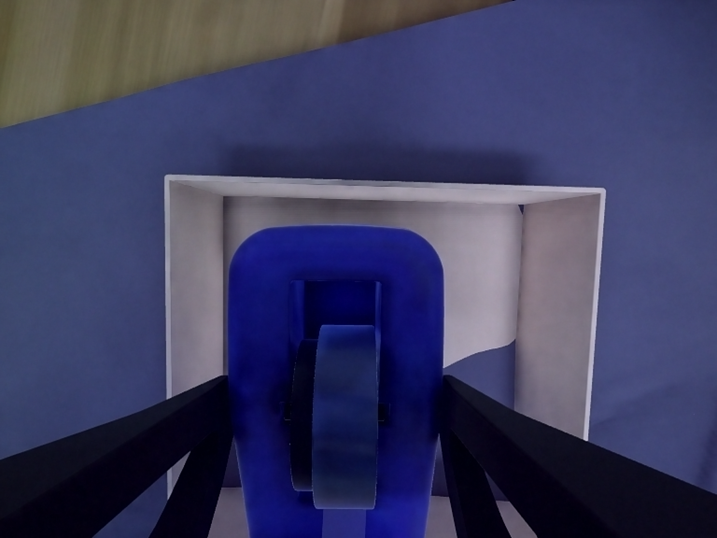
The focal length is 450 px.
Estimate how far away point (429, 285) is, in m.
0.101
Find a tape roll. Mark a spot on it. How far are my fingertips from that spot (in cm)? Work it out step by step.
Where the fingertips would meet: at (336, 396), depth ≈ 11.7 cm
Tape roll: at (334, 444), depth ≈ 8.7 cm
Forward = object depth − fingertip depth = 8.7 − 11.7 = -3.0 cm
Right of the fingertips ≈ 0.1 cm
Down from the fingertips ≈ 0.1 cm
Distance = √(forward² + right² + down²) = √((-3.0)² + 0.1² + 0.1²) = 3.0 cm
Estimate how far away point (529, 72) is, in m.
0.211
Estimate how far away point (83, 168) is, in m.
0.214
